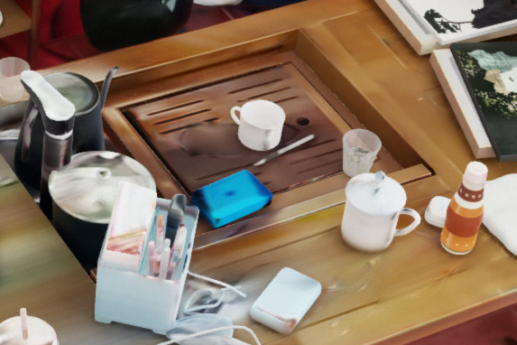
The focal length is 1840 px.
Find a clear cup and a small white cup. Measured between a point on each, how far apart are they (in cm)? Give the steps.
Clear cup: pixel (7, 69), depth ≈ 310.8 cm
Small white cup: pixel (265, 123), depth ≈ 319.5 cm
Difference across the image ≈ 44.6 cm
Depth difference = 319.5 − 310.8 = 8.7 cm
Straight-line distance = √(difference across the image² + depth difference²) = √(44.6² + 8.7²) = 45.4 cm
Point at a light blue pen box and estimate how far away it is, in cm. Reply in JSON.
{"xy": [158, 287], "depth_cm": 266.9}
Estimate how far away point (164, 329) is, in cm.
272.3
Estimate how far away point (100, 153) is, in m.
2.947
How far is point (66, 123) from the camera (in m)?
2.847
